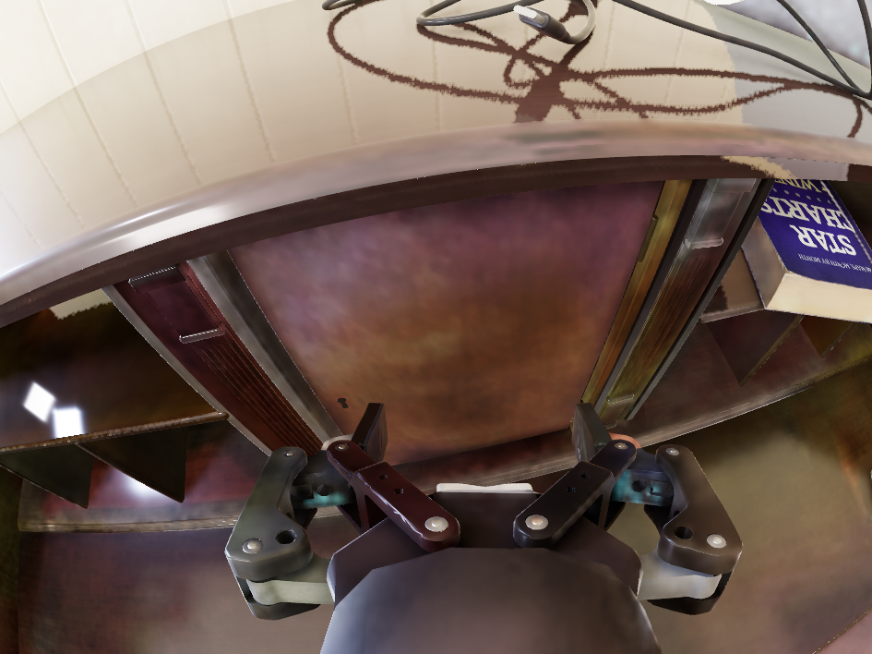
Operator: How far is point (491, 421) displaced sideways from the gripper fingers?
Robot: 0.8 centimetres right
Operator: Whether point (627, 329) is to the gripper's right. Return a boolean.
Robot: True
Operator: How far off is point (491, 421) from whoever took this picture?
Robot: 27.7 centimetres
Operator: In this image, is point (45, 329) less than 17 centimetres from the tips of the fingers? Return a boolean.
Robot: False
Operator: Along the gripper's pointing direction, how far is the fingertip plane from point (627, 329)?
Robot: 1.3 centimetres
